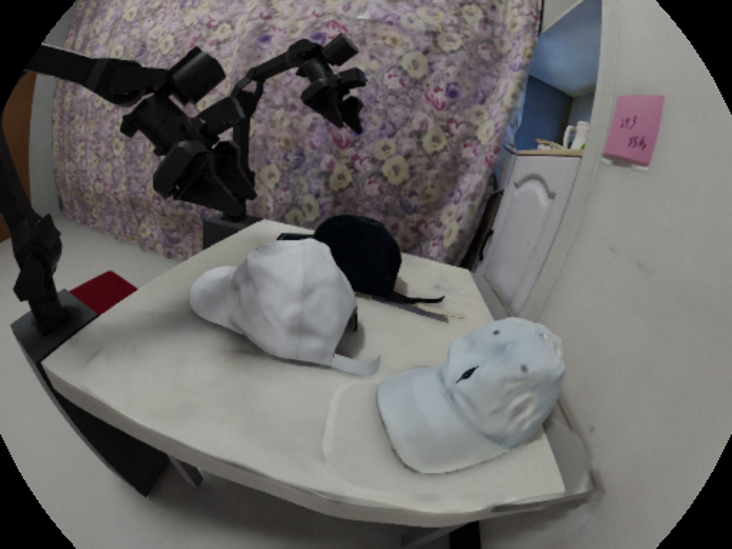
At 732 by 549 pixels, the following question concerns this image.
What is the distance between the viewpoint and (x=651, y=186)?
0.24 meters

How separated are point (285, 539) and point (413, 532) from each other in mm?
298

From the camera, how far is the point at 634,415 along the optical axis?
0.21m

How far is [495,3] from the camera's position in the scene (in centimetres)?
59.4

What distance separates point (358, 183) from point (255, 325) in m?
0.81

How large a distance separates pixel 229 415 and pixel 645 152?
2.273 ft

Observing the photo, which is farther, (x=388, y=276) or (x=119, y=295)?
(x=119, y=295)

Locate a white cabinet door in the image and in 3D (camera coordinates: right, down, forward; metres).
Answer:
[526, 225], at (0.451, -0.138, 0.672)

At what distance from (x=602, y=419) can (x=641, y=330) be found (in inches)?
5.62

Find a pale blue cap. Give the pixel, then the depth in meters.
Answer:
[506,396], 0.244 meters

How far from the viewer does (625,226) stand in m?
0.31

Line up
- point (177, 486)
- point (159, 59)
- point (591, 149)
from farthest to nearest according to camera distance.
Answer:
point (159, 59)
point (177, 486)
point (591, 149)

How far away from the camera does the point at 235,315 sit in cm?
32.9

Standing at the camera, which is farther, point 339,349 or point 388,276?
point 388,276

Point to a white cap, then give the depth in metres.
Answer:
(308, 295), 0.318 metres

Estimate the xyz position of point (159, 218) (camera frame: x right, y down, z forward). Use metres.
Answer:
(-1.143, -0.312, 1.200)

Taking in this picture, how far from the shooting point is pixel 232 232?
0.71 metres

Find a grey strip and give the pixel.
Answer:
(385, 299)

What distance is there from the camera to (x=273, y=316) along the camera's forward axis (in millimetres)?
319

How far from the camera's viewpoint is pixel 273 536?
1.327 ft

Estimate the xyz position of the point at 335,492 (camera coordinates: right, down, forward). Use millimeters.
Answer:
(-28, 196, 192)
